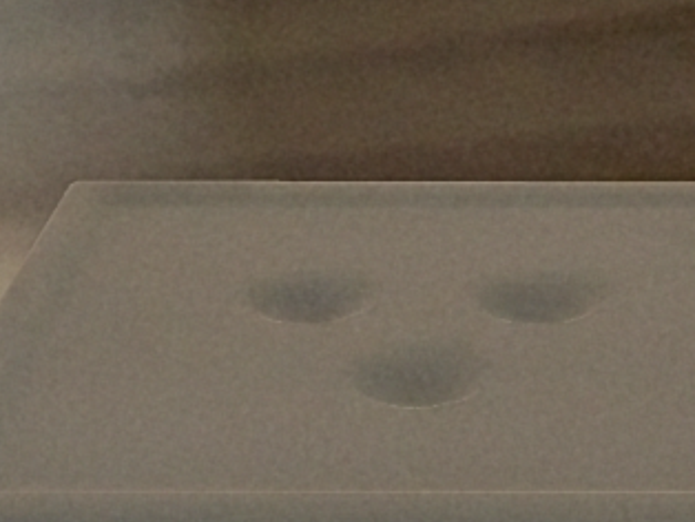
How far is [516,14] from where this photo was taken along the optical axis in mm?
176

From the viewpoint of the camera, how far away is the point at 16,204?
0.607ft

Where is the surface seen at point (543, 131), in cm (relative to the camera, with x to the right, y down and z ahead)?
(1.8, -1.2, 18.0)

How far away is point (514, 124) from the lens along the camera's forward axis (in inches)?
7.08

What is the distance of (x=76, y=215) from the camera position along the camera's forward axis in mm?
132

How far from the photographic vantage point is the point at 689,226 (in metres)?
0.13

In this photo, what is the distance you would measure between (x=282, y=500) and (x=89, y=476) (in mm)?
11

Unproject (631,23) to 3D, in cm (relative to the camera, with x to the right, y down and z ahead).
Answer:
(2.6, -2.2, 17.6)

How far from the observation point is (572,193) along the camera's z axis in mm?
135

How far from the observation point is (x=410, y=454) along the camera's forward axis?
0.323 ft

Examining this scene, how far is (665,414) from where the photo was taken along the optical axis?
0.335 ft

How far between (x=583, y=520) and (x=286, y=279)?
37mm

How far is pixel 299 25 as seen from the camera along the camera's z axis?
0.582ft

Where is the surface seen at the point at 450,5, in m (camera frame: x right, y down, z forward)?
(0.009, -0.023, 0.176)
